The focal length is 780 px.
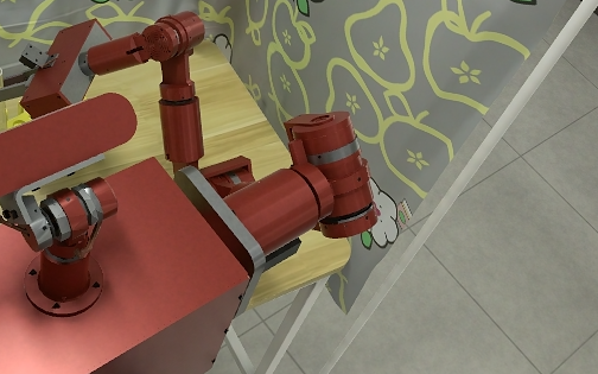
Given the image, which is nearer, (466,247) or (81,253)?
(81,253)

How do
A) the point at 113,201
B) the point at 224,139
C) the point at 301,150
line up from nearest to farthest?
the point at 113,201 → the point at 301,150 → the point at 224,139

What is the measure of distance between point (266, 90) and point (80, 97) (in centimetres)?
49.4

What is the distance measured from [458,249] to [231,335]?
875mm

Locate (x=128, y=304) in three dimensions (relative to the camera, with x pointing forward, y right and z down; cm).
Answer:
(70.9, -15.4, 10.7)

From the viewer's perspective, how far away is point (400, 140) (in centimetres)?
122.2

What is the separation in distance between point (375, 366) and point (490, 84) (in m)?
1.269

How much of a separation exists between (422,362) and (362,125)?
1120mm

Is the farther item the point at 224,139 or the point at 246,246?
the point at 224,139

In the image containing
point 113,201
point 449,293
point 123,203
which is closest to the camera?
point 113,201

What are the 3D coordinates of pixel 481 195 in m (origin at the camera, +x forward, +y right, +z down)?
(2.635, 0.614, 0.028)

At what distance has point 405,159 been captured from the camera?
1.239 m

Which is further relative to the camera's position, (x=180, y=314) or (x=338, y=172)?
(x=338, y=172)

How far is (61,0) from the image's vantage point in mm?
1417

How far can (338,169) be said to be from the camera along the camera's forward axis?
36.87 inches

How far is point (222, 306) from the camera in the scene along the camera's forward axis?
77.2cm

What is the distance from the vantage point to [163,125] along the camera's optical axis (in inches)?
45.24

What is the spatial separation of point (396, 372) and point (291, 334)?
0.639 metres

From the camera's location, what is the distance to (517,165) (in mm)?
2764

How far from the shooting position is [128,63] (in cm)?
109.8

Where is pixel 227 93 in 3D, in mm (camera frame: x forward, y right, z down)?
(1596, -146, -191)

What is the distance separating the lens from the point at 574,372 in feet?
7.602

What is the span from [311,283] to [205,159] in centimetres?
31.0
